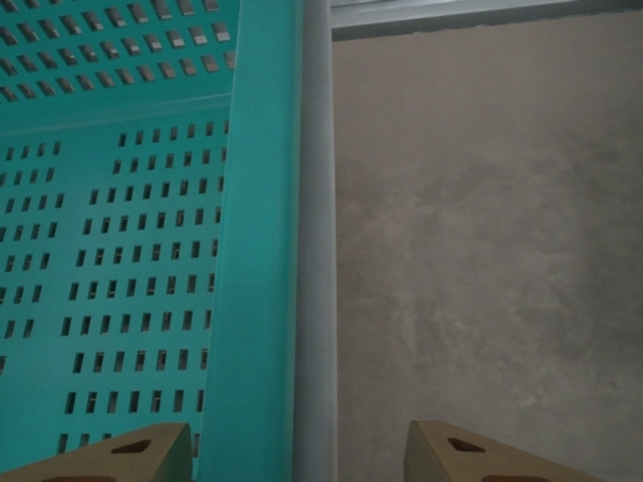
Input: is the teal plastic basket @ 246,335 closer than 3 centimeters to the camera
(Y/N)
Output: N
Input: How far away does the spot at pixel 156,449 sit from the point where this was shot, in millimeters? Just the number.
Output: 76
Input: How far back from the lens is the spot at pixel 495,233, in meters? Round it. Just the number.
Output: 0.21
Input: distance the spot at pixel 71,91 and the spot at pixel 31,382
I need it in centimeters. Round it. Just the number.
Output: 14
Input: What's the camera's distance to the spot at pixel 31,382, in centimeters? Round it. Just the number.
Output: 20
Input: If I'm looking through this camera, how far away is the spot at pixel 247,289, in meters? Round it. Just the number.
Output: 0.08
